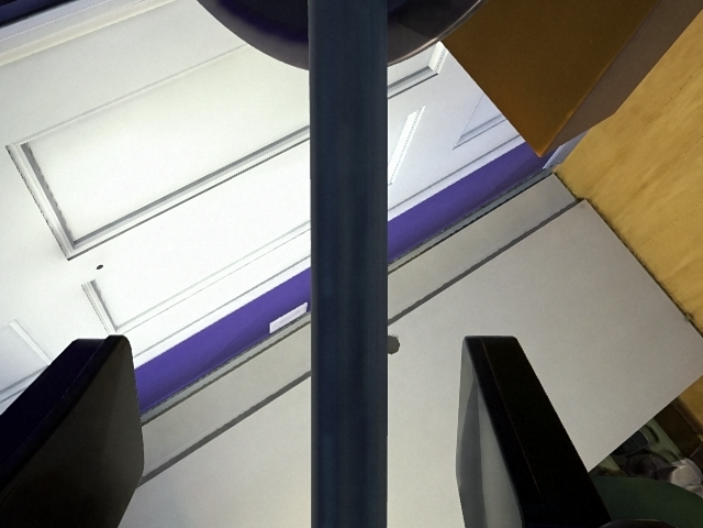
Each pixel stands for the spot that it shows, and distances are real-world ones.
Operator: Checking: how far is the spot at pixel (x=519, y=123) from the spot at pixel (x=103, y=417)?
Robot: 6.2 inches
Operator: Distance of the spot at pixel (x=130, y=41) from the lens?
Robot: 26.4 inches
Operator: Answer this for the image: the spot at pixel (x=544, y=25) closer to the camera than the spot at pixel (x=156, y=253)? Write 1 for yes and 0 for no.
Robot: 1
